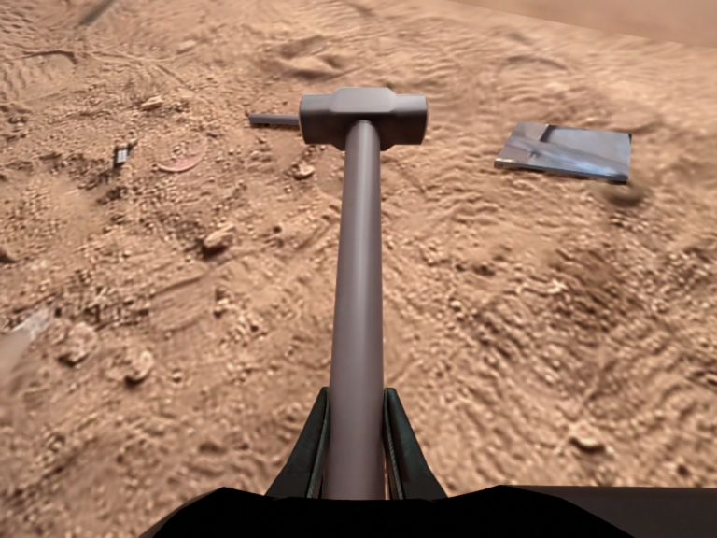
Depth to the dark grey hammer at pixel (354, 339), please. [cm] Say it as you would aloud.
Eleven centimetres
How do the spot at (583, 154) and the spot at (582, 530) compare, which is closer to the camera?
The spot at (582, 530)
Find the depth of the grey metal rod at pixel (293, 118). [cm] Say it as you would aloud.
Thirty-four centimetres
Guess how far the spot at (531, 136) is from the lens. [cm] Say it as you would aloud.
Thirty-three centimetres
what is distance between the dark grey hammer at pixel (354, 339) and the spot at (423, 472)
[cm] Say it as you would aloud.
Five centimetres
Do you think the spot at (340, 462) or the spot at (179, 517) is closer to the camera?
The spot at (179, 517)
